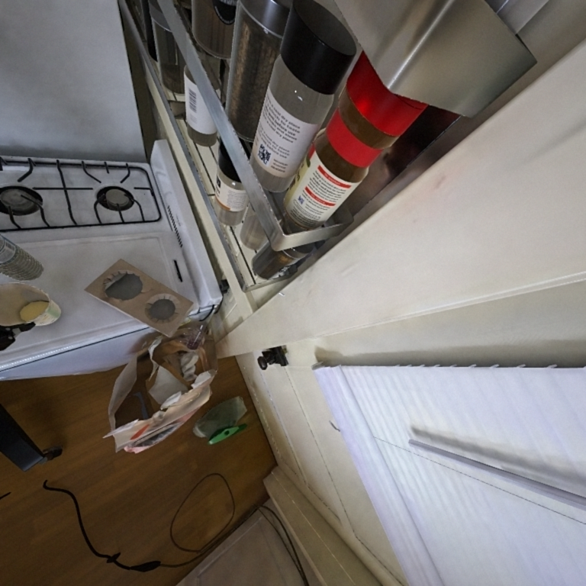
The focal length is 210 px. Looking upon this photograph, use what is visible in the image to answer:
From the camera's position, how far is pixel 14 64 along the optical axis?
0.492 m

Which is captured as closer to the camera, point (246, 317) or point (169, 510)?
point (246, 317)

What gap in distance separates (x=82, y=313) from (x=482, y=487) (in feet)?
2.859

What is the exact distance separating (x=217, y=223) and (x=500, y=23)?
282mm

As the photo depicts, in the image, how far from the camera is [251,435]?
146.0 centimetres

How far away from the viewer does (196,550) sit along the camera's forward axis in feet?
3.842

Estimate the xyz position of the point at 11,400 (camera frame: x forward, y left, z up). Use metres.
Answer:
(1.059, 1.439, -0.551)

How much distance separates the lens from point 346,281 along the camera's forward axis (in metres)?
0.213

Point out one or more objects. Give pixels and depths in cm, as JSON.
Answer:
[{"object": "spice bottle", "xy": [320, 173], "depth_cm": 14.4}, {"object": "coffee cup", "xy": [17, 301], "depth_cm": 44.8}, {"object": "crumpled tissue", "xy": [188, 360], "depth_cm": 78.4}, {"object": "brown cardboard box", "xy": [156, 314], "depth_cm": 61.4}]

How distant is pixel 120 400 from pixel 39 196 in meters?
0.710

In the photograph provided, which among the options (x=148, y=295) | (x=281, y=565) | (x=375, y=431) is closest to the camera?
(x=375, y=431)

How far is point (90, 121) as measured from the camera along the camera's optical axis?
647 millimetres

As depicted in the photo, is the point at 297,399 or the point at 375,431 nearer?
the point at 375,431

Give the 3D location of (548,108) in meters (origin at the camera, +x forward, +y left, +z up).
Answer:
(0.088, -0.108, 0.078)

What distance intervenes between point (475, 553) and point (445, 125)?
57.1cm

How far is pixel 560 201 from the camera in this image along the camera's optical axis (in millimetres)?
92

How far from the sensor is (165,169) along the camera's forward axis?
2.301 ft

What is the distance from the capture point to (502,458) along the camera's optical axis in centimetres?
24.7
